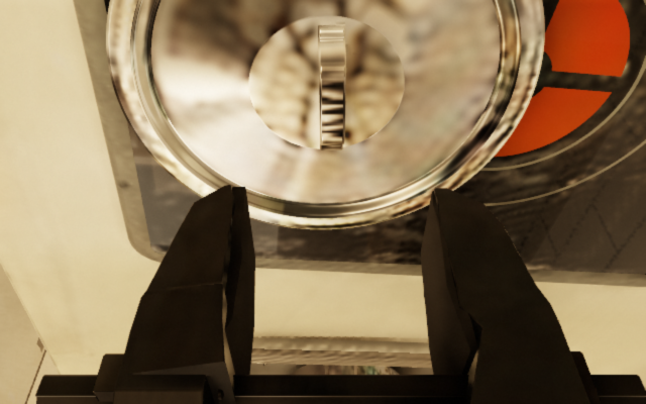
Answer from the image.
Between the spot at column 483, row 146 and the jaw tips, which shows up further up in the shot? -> the spot at column 483, row 146
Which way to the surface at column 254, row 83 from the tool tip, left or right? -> left
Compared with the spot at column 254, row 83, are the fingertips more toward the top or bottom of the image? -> bottom
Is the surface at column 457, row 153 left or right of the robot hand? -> right
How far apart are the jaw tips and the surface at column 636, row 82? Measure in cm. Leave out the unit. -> 8.2
